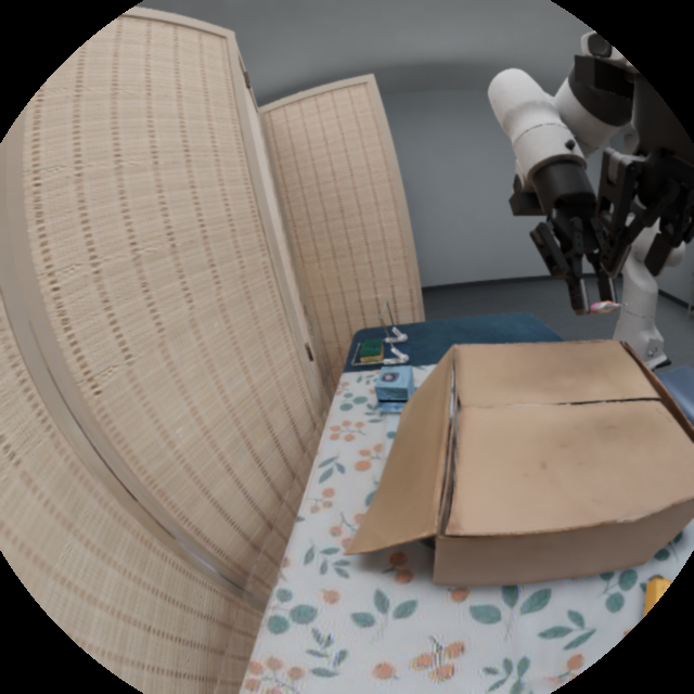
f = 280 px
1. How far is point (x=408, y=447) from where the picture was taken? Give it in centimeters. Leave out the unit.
35.6
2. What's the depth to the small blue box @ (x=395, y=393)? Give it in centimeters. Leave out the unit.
56.3
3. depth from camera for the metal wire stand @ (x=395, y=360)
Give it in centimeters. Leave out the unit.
77.7
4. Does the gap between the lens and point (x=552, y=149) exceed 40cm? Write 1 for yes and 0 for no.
0
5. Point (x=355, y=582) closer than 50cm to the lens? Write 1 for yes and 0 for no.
1
